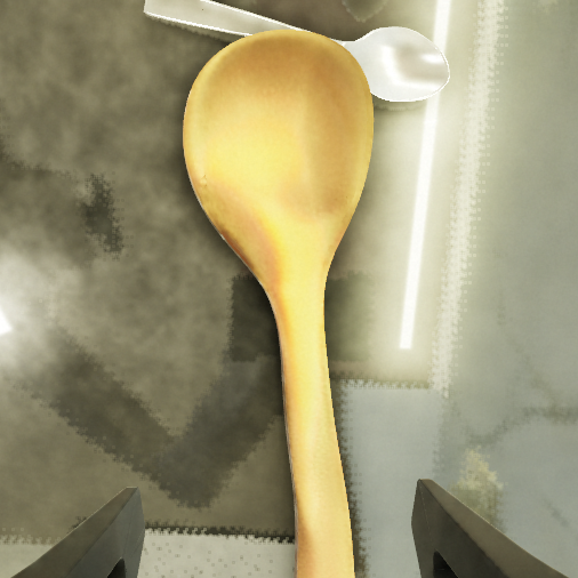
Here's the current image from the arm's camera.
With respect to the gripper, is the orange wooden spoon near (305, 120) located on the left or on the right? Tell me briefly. Right, judging by the image.
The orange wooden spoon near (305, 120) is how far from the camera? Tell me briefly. 6.8 inches.
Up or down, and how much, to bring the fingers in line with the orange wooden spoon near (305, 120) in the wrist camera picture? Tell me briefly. Roughly 3.1 inches up.
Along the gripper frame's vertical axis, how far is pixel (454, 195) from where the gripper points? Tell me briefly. It's 2.0 inches up in the gripper's frame.
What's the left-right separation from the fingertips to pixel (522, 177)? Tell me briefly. Looks like 3.7 inches to the right.
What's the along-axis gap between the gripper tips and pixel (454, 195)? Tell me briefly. About 4.3 inches along the axis.
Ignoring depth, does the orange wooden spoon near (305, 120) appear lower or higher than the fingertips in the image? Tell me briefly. The orange wooden spoon near (305, 120) is higher in the image.
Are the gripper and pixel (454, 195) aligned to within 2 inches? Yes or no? no
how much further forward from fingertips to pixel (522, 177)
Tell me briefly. Around 4.3 inches to go.
